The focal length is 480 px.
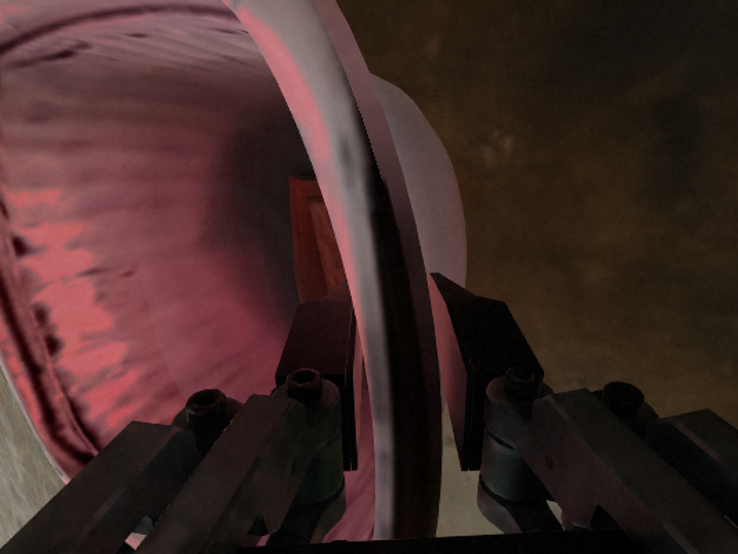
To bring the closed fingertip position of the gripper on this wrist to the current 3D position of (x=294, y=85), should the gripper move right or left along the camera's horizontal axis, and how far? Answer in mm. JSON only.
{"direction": "left", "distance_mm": 20}

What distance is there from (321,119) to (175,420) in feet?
0.17

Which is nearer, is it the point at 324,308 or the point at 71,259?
the point at 324,308

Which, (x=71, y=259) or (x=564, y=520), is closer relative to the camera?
(x=564, y=520)

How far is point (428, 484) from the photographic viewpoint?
9.8cm

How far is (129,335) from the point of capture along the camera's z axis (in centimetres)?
24.7

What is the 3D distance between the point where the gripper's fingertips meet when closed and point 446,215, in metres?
0.03

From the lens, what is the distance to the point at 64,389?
0.23 meters

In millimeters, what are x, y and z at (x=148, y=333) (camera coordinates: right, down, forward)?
(-112, 29, 253)

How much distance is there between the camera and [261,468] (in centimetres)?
5.0

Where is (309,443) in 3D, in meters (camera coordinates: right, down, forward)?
(-0.008, 0.022, 0.065)

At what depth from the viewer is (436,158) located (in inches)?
6.18

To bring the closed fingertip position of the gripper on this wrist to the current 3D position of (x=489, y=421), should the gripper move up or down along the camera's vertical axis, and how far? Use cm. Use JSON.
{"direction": "down", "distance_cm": 2.0}

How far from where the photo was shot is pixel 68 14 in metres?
0.14

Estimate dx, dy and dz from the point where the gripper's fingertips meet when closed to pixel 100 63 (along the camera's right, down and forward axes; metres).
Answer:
(-0.106, -0.080, 0.047)

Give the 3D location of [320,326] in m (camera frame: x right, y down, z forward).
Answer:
(-0.009, 0.009, 0.093)

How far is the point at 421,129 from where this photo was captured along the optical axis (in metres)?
0.15

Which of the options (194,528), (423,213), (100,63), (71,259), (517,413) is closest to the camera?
(194,528)

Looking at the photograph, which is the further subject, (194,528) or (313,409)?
(313,409)

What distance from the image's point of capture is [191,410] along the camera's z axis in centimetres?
6.4

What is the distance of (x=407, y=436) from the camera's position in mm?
93

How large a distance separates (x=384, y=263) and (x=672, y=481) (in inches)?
2.01

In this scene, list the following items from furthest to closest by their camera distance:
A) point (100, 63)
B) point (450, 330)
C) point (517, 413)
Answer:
point (100, 63), point (450, 330), point (517, 413)

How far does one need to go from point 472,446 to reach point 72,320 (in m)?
0.21

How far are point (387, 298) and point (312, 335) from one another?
16 mm

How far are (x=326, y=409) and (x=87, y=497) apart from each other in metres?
0.03
